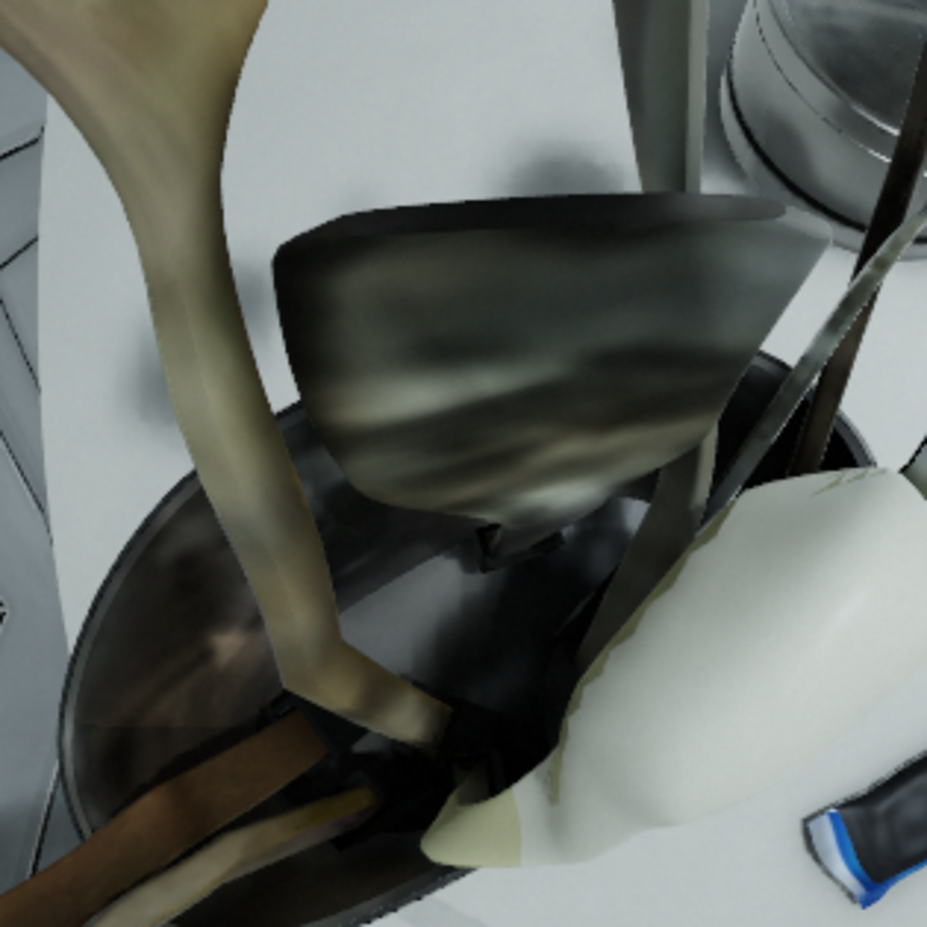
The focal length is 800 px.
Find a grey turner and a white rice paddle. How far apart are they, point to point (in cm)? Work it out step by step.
Grey turner: pixel (495, 422), depth ≈ 14.1 cm
White rice paddle: pixel (807, 604), depth ≈ 10.3 cm
Offset across the image ≈ 5.1 cm
Depth offset = 14.1 − 10.3 = 3.8 cm
Total distance = √(offset across the image² + depth offset²) = √(5.1² + 3.8²) = 6.4 cm
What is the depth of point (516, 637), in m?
0.289
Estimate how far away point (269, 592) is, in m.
0.153
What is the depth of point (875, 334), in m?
0.333
